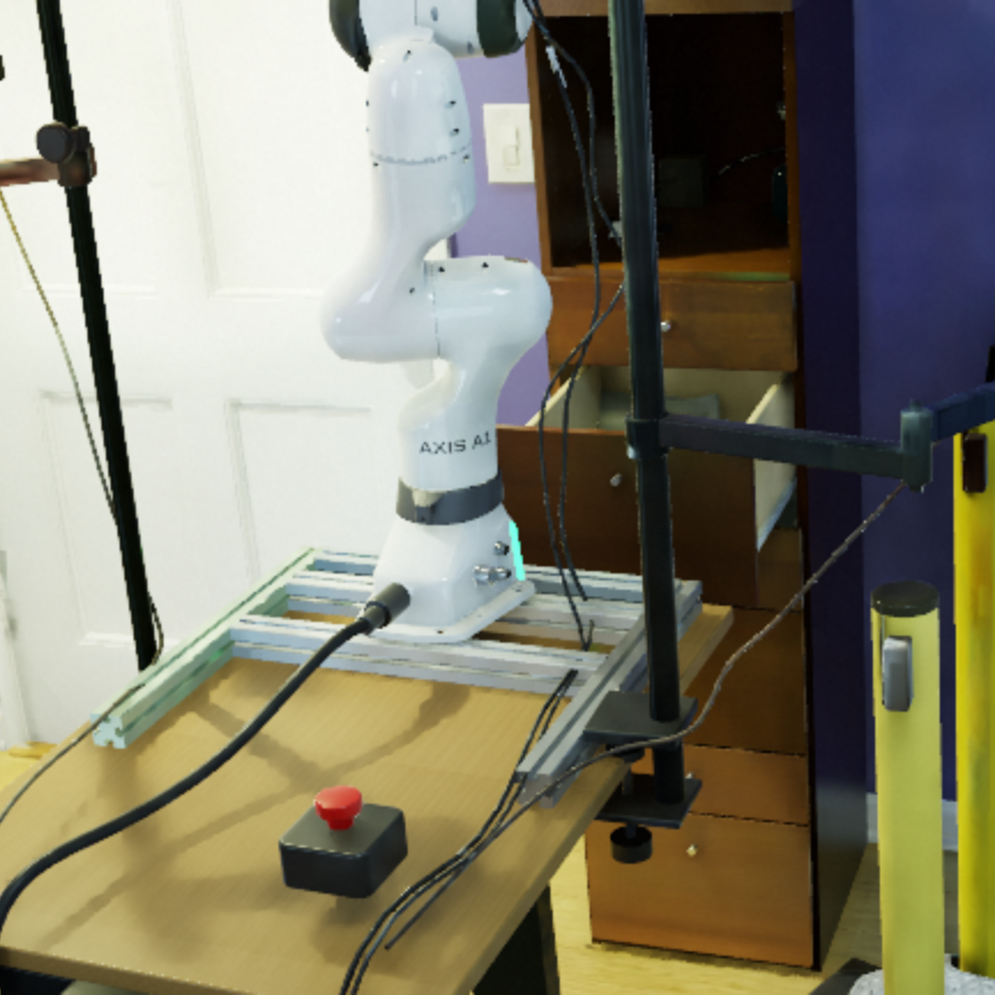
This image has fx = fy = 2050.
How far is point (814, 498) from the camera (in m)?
2.880
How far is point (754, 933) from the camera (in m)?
3.113
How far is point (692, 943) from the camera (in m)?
3.156
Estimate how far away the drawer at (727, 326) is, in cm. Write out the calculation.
Real span ≈ 12.5 cm
Edges: (726, 370), (729, 281)
Span in pixels = √((729 - 726)² + (370 - 281)²) = 89 px
Distance = focal length · real span / span in pixels = 2050 · 12.5 / 89 = 287.9 cm
